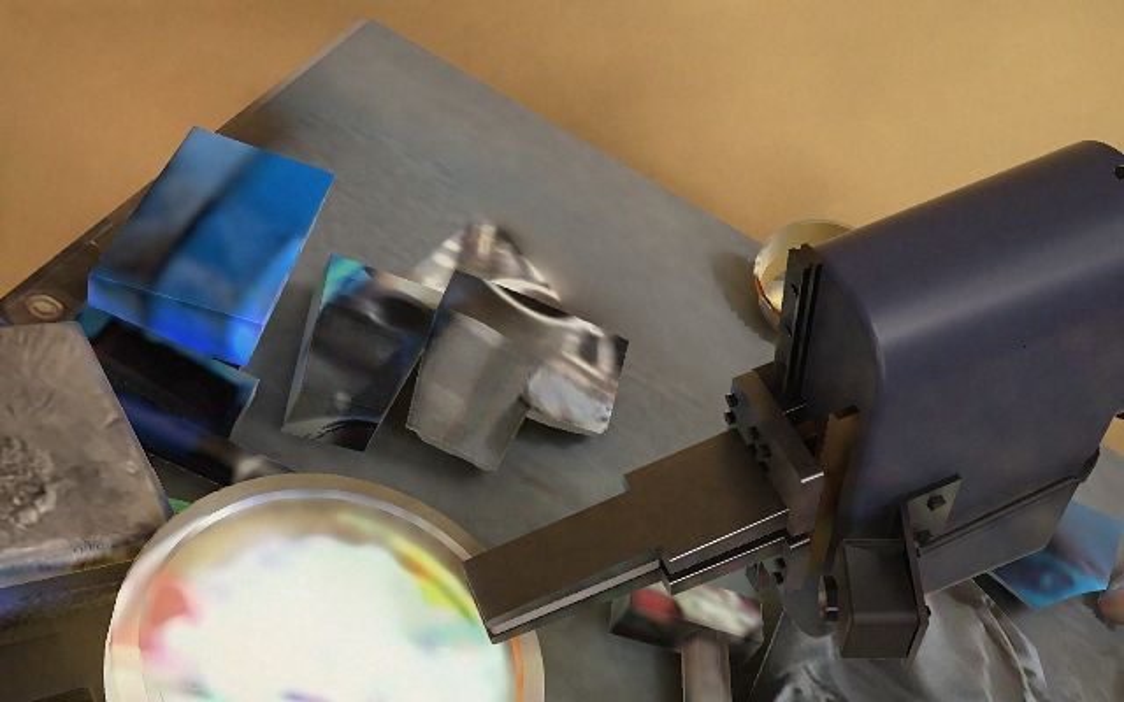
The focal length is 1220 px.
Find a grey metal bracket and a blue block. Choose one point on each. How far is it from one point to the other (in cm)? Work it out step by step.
Grey metal bracket: at (534, 358), depth: about 54.7 cm
Blue block: at (190, 295), depth: about 45.4 cm
Offset in the image plane: about 12.9 cm
Depth offset = 54.7 - 45.4 = 9.3 cm
Distance = sqrt(offset in the image plane^2 + depth offset^2) = sqrt(12.9^2 + 9.3^2) = 15.9 cm
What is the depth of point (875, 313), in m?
0.27
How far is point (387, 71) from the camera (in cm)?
79.1
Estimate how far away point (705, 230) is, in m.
0.83
